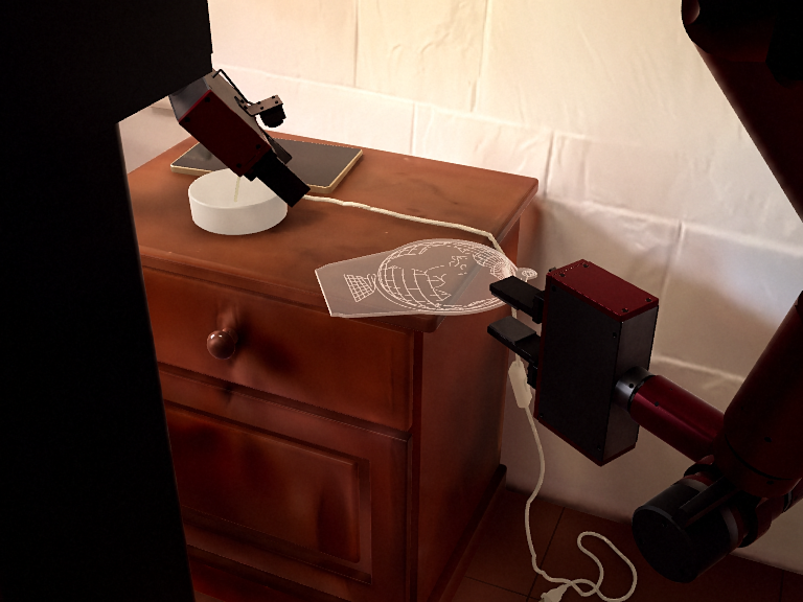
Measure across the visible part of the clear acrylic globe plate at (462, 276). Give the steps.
Real span ≈ 21.0 cm
Edge pixels: (318, 280), (536, 275)
Span in pixels = √((536 − 318)² + (280 − 275)²) = 218 px
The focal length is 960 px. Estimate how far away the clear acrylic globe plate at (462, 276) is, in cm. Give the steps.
Distance from the camera = focal length × real span ÷ span in pixels = 960 × 21.0 ÷ 218 = 92.5 cm
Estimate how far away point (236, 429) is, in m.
1.062
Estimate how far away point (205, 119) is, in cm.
90.5
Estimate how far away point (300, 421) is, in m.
1.005
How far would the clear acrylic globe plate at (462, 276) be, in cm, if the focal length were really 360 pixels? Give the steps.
Distance from the camera = focal length × real span ÷ span in pixels = 360 × 21.0 ÷ 218 = 34.7 cm
